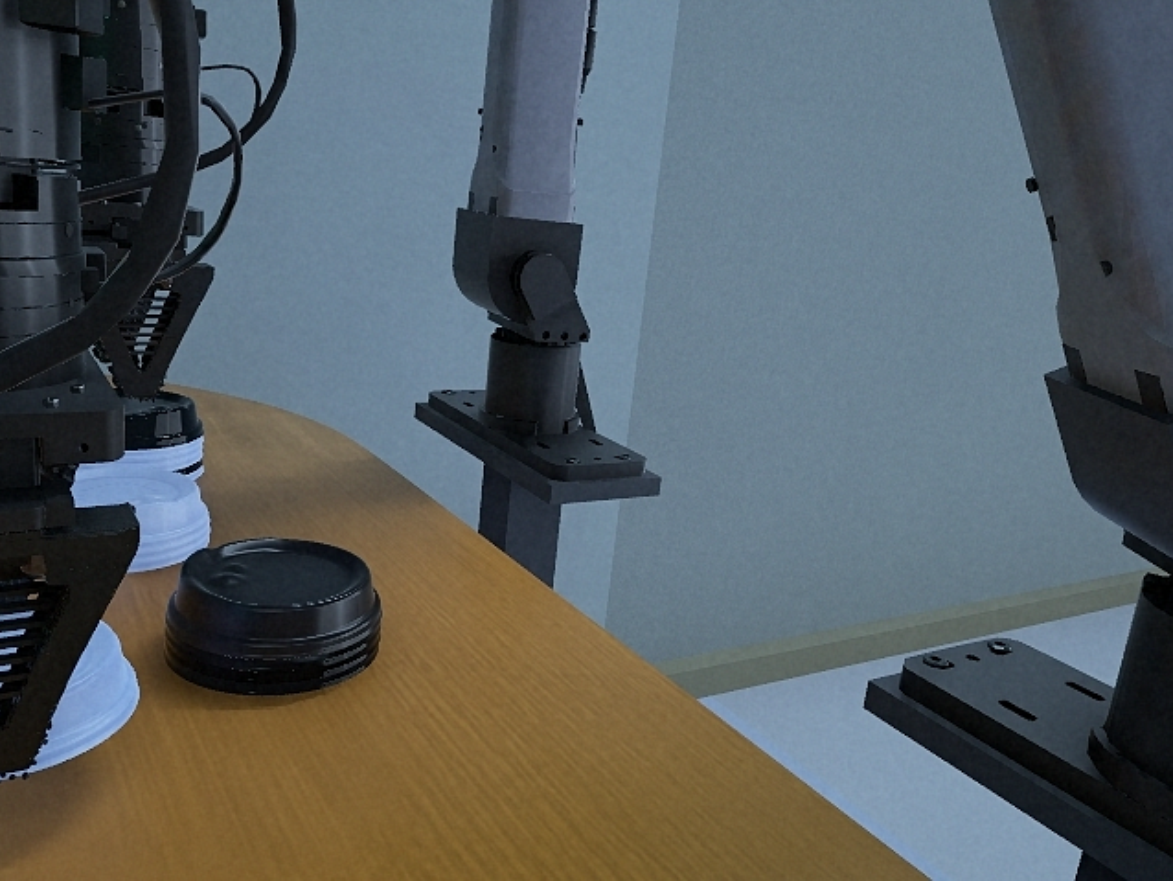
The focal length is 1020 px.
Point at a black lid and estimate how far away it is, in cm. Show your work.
Position in the image: (238, 596)
Endpoints: (169, 598), (380, 598)
Apparent size = 380 - 169 = 211 px
Actual size ≈ 7.9 cm
Depth = focal length * actual size / apparent size = 1020 * 7.9 / 211 = 38.2 cm
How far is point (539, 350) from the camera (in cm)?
66.1
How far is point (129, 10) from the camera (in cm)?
51.1
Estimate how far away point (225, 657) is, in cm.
36.5
